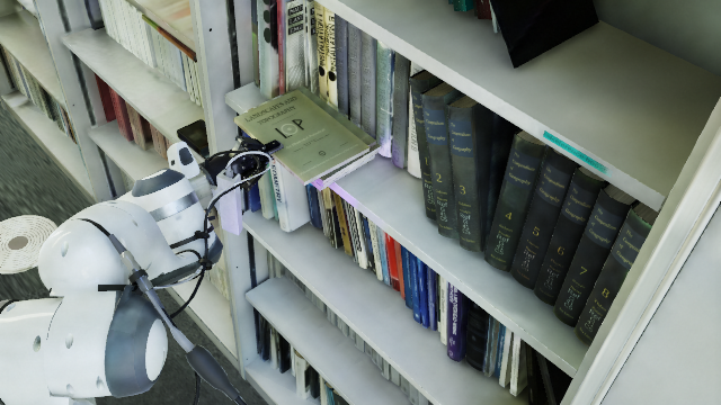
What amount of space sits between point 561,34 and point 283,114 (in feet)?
1.975

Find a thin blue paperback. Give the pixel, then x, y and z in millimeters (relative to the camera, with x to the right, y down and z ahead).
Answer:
(423,290), at (139, 197, 1504)

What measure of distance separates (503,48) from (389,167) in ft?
1.431

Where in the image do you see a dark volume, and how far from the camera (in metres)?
[525,158], 1.026 metres

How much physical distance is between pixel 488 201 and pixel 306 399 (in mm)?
1296

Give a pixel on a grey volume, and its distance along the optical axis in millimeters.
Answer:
(354, 119), 1429 millimeters

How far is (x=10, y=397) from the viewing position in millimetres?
723

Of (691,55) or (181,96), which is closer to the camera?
(691,55)

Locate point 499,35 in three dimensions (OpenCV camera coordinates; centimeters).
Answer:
(21.4, -25.7, 103.5)

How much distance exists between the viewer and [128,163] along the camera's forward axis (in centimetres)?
242.2

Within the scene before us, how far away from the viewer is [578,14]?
1.045 m

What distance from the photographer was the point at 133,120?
2.416 metres

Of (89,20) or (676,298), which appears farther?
(89,20)

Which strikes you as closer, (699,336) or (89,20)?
(699,336)

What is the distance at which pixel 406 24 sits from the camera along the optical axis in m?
1.043

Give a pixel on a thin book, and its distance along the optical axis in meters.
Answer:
[309,136], 1.352 meters

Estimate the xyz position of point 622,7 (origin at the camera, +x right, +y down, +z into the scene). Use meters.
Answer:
(0.408, -0.305, 1.051)

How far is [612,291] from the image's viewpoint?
0.992 m

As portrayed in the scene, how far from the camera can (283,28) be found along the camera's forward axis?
4.527 ft

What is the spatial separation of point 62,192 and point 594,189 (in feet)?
8.464

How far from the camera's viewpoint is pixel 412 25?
3.417 ft
